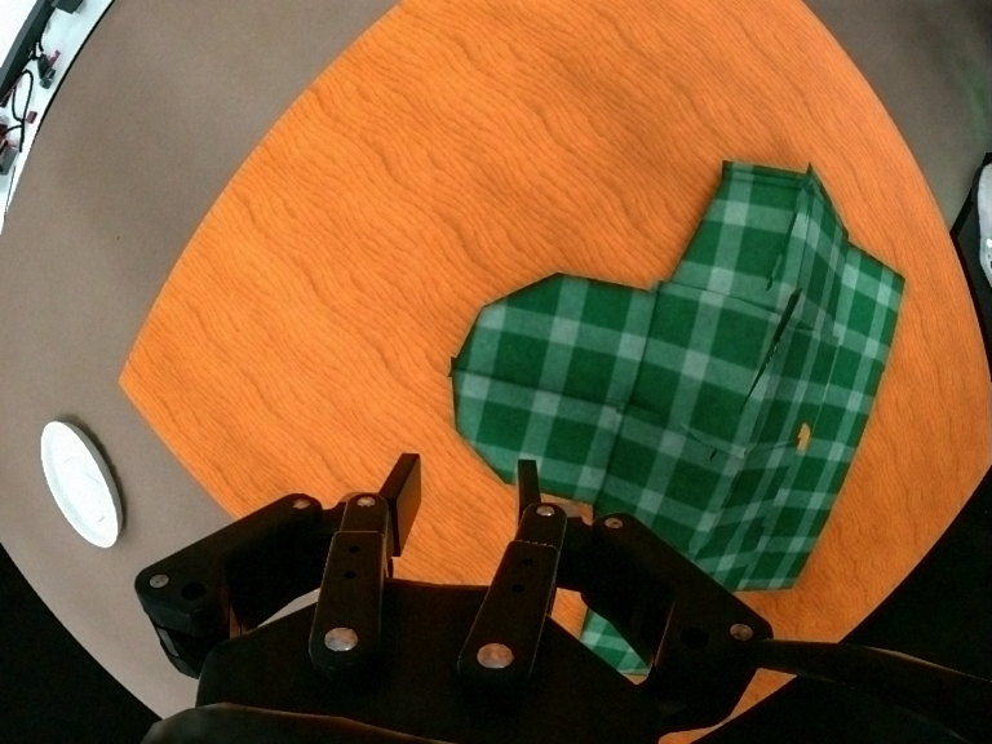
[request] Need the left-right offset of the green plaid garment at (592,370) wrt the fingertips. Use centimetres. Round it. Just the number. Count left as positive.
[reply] -6
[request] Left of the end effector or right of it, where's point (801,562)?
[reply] right
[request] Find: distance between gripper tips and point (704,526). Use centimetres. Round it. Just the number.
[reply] 16
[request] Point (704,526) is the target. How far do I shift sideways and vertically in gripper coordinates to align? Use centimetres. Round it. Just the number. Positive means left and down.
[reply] (-13, 6)
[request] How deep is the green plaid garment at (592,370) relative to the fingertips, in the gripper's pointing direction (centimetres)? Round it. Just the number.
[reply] 9
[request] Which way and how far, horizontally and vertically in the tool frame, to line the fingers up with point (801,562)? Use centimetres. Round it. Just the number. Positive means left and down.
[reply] (-25, 13)
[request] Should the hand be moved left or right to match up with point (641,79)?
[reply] right
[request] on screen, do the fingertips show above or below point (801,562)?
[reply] above
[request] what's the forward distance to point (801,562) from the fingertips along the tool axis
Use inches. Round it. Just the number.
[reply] 3
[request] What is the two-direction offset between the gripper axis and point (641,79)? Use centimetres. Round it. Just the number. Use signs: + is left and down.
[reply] (-9, -20)
